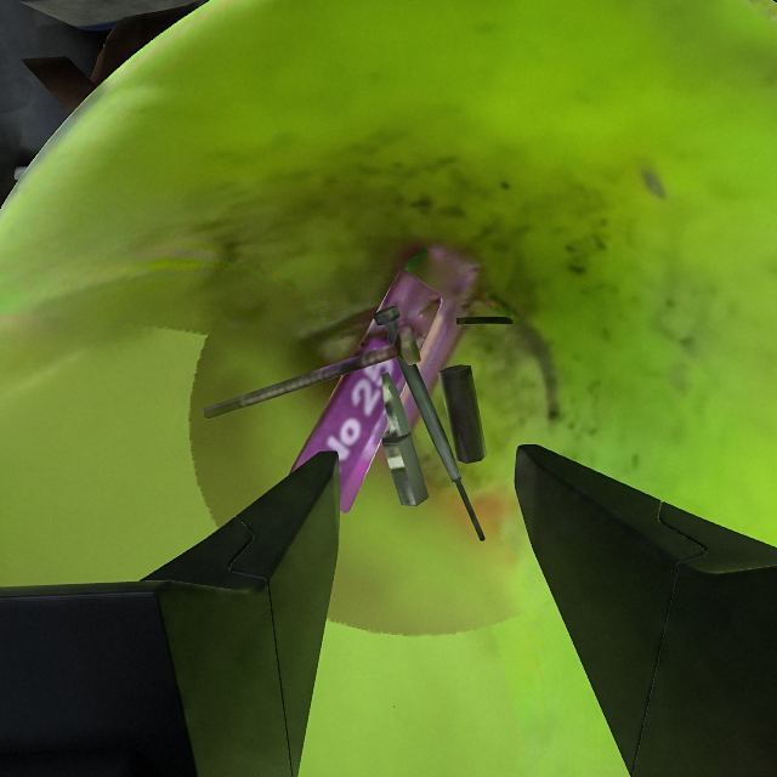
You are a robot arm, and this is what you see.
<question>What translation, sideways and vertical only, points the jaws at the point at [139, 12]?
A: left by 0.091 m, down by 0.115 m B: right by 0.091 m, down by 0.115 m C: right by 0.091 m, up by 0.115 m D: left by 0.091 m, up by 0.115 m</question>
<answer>D</answer>
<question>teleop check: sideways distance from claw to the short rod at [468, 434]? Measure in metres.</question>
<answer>right by 0.016 m</answer>
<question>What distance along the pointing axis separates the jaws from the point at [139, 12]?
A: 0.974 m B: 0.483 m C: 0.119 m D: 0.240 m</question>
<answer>C</answer>
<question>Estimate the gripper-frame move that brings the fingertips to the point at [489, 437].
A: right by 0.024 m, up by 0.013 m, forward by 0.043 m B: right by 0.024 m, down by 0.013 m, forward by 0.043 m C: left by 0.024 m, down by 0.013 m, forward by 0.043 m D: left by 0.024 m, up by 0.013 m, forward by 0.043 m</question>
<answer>B</answer>
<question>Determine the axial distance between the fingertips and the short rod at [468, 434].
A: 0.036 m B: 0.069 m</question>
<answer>A</answer>
